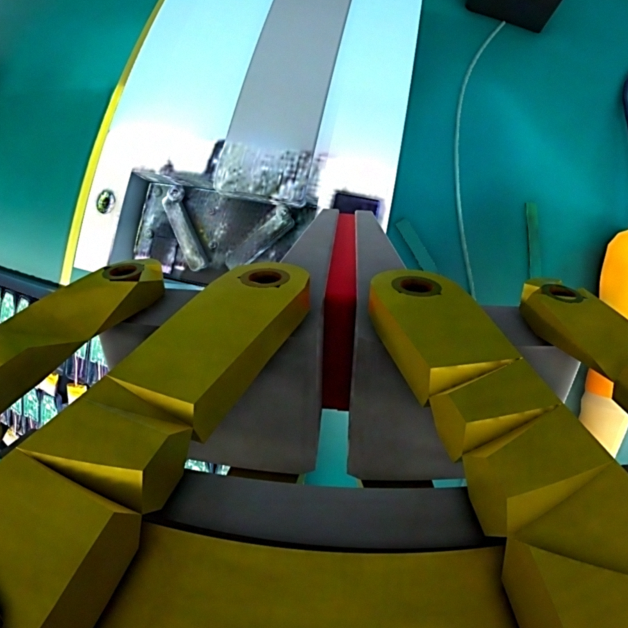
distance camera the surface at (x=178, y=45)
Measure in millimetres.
136 millimeters
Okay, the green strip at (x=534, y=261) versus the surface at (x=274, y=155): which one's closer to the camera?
the surface at (x=274, y=155)
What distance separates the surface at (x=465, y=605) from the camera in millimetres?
15 millimeters
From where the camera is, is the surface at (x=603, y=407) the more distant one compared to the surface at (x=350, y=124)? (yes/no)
yes
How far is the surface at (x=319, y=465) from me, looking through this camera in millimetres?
230 millimeters
